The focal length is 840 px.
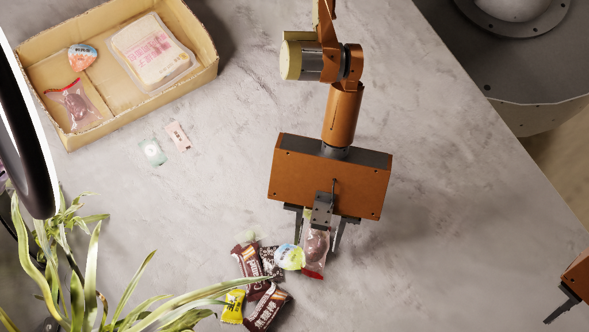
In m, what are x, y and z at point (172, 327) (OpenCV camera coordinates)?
(-0.147, 0.194, 1.013)

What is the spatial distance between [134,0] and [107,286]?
44.9 cm

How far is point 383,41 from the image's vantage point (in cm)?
139.3

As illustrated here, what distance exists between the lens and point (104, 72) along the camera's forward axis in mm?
1301

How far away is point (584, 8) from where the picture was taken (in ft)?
5.364

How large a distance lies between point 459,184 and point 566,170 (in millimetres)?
683

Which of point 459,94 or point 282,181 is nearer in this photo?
point 282,181

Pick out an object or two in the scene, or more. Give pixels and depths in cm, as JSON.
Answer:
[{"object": "blue-green round snack", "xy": [284, 255], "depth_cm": 120.3}, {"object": "brown chocolate bar", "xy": [272, 308], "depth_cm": 116.9}, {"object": "potted spider plant", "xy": [171, 317], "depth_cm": 90.3}]

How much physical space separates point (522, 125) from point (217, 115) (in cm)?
64.0

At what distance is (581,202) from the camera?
186.3 centimetres

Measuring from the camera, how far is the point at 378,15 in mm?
1411

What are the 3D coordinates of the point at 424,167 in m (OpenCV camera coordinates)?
(0.203, 0.002, 1.311)

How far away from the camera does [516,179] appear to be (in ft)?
4.341

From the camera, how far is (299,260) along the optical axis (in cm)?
119.5

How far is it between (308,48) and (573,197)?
1.067 metres

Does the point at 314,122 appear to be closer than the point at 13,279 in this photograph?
No

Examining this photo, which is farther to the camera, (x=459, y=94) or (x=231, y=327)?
(x=459, y=94)

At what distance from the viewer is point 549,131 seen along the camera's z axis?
1.924m
